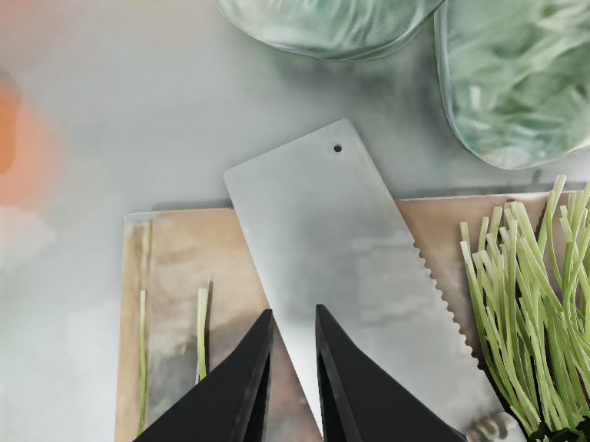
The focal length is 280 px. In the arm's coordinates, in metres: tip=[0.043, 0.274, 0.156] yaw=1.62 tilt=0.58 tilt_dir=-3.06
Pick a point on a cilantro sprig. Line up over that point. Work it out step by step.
Cilantro sprig: pixel (512, 242)
Where the gripper would land: (296, 300)
Error right in the image ≈ 0.128 m
Error up in the image ≈ 0.036 m
Image right, in the arm's axes = (cos(yaw), sin(yaw)) = (cos(1.62), sin(1.62)) = (-0.049, 0.999)
Image up, in the arm's axes = (-sin(yaw), cos(yaw)) = (-0.999, -0.049)
Move = error right · image right + error up · image up = 0.128 · (-0.049, 0.999) + 0.036 · (-0.999, -0.049) = (-0.042, 0.126) m
New position = tip + move = (0.043, 0.274) + (-0.042, 0.126) = (0.001, 0.400) m
Distance to move = √((-0.042)² + 0.126²) = 0.133 m
Lined up already (within 0.02 m)? 0.133 ≥ 0.02, so no
